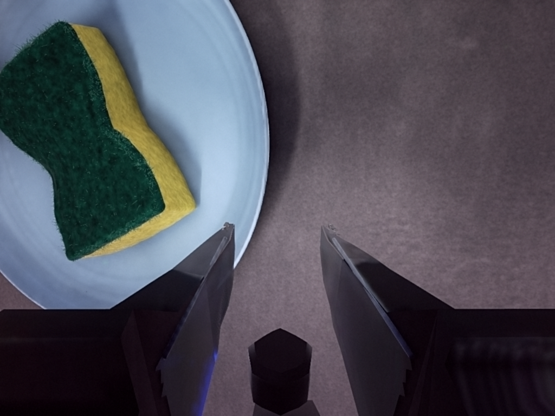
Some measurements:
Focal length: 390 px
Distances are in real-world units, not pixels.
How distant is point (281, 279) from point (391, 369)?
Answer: 11.3 centimeters
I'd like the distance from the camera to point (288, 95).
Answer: 17.5 centimeters
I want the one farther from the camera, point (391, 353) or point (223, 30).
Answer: point (223, 30)
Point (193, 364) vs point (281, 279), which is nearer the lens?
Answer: point (193, 364)
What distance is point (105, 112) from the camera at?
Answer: 17.7 centimeters
